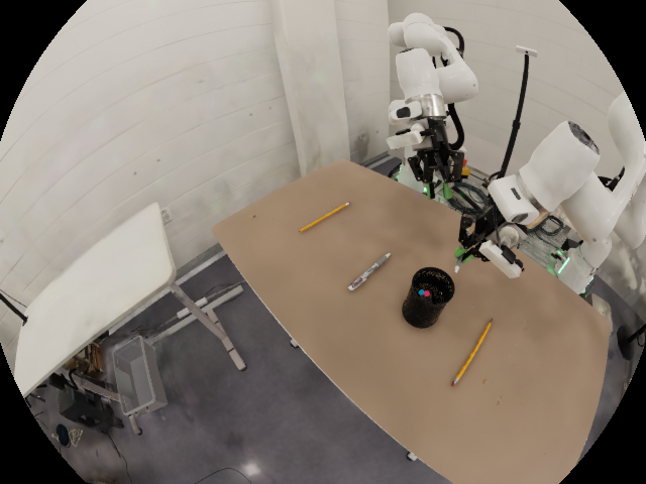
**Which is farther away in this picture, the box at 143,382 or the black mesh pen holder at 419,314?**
the box

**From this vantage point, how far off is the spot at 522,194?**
25.0 cm

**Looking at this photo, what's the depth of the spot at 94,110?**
72.5 cm

